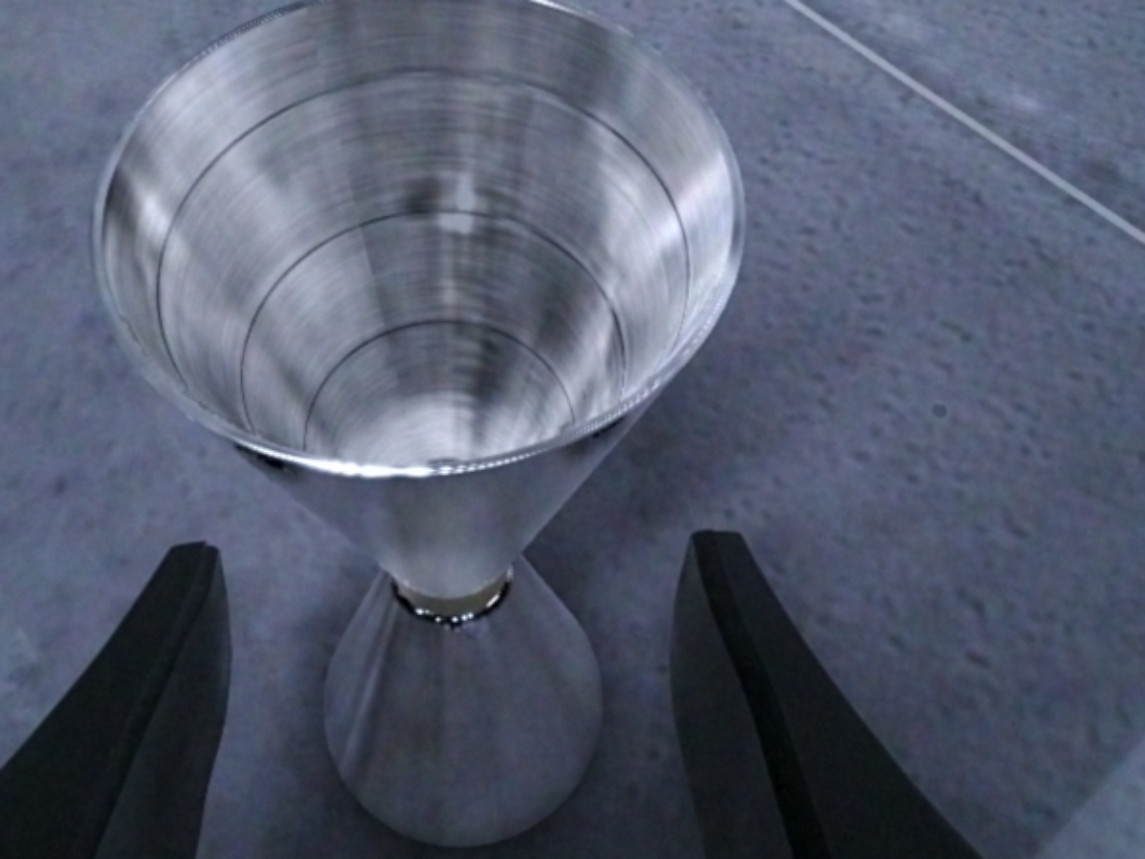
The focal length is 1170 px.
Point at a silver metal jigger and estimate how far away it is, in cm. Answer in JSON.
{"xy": [287, 189], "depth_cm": 10.5}
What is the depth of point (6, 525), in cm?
19.3
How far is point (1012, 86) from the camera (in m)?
0.26
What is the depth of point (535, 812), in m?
0.16
